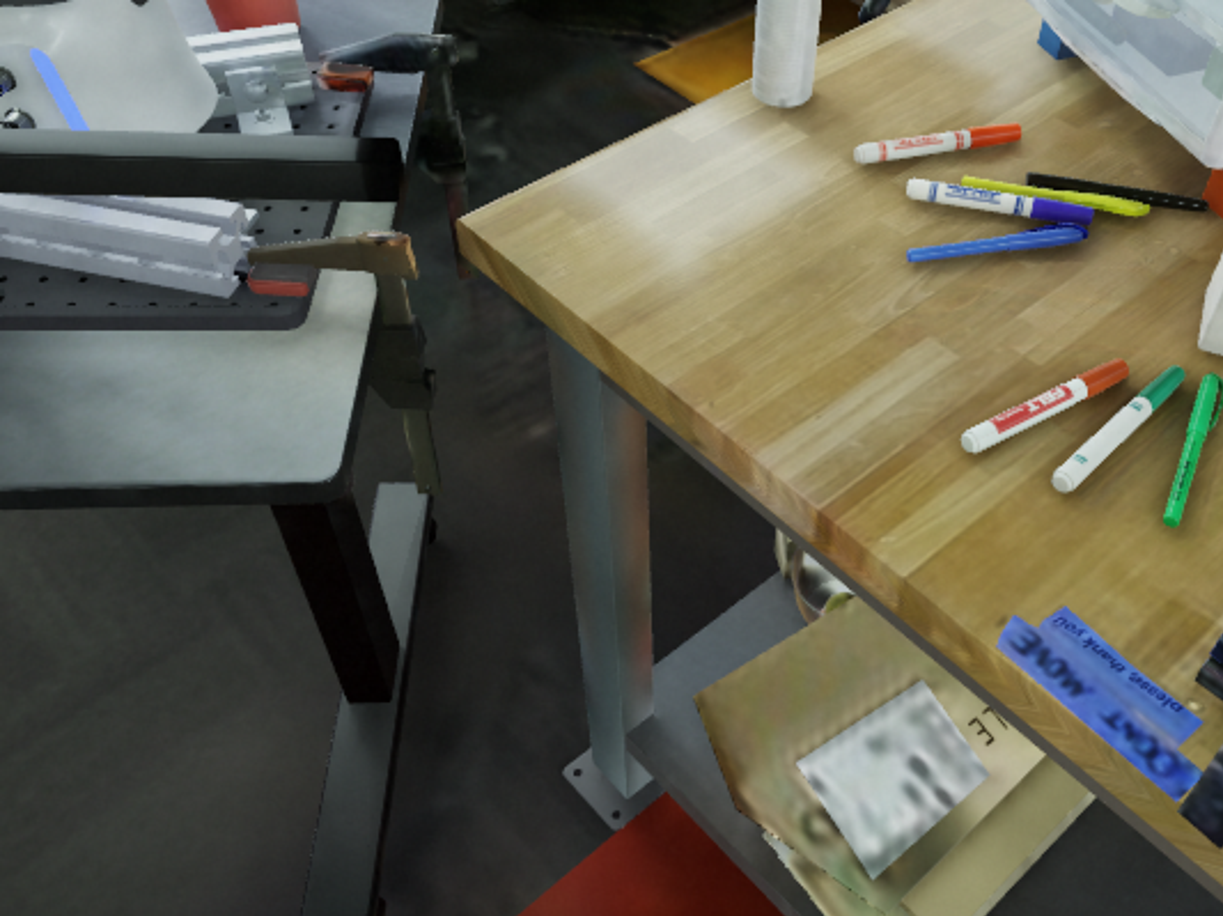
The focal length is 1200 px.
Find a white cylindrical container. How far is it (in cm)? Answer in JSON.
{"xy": [781, 44], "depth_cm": 93.8}
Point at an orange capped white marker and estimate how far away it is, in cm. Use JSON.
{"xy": [863, 154], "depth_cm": 92.1}
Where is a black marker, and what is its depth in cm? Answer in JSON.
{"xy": [1155, 198], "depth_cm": 90.2}
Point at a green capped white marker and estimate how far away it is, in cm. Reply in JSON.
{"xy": [1075, 469], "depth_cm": 70.8}
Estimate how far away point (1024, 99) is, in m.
1.003
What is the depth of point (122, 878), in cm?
130.3
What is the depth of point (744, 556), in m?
1.623
